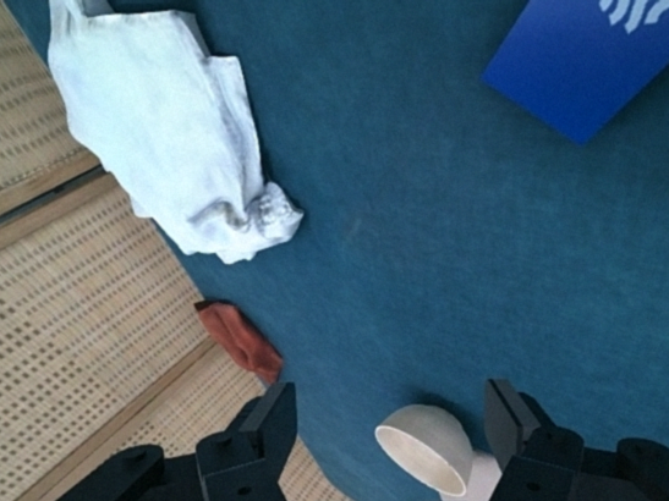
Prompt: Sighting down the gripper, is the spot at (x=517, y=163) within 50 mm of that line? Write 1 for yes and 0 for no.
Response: 0

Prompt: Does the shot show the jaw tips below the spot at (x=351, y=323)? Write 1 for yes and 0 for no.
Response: 1

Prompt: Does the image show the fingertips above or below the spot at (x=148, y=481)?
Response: above

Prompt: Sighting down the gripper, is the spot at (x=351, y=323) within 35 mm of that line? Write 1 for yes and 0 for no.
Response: 0

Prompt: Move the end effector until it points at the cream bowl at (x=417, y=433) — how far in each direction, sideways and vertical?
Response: 28 mm to the right; 151 mm down

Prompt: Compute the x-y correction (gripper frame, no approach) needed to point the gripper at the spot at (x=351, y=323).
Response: 43 mm to the left; 52 mm down

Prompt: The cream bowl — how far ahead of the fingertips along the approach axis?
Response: 257 mm

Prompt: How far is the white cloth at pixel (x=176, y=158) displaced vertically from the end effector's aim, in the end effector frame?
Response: 114 mm up

